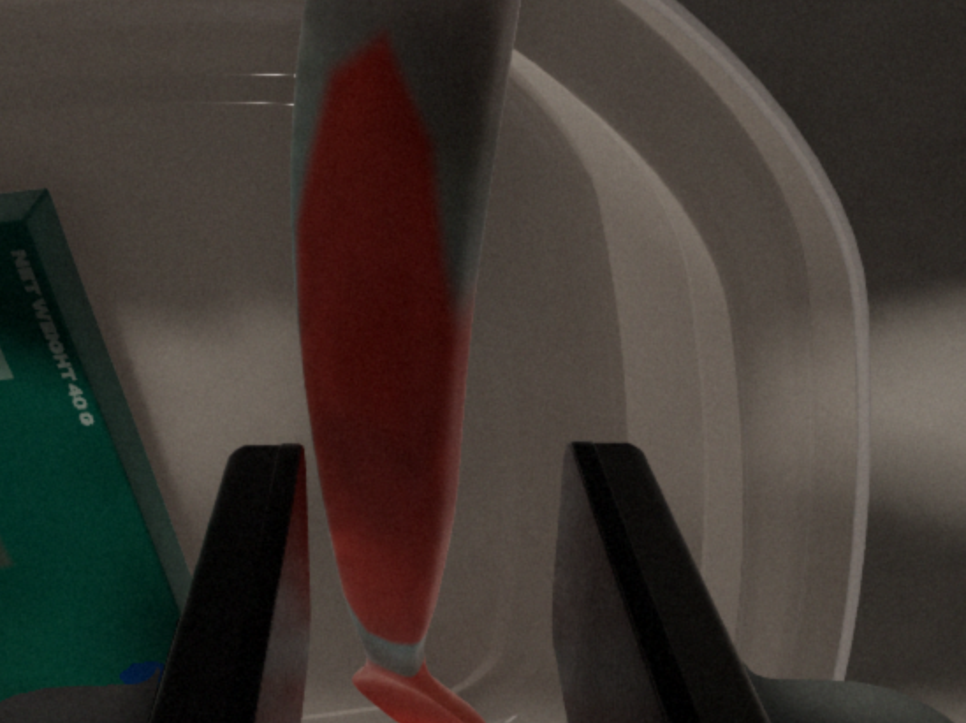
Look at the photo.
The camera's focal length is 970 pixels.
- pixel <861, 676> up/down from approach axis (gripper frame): down by 7.0 cm
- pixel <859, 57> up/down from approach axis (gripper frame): up by 3.5 cm
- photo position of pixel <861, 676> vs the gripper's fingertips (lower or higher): lower
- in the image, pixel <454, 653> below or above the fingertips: below
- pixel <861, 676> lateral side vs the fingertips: right
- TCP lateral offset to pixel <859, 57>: right by 4.8 cm
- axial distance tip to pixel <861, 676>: 5.8 cm
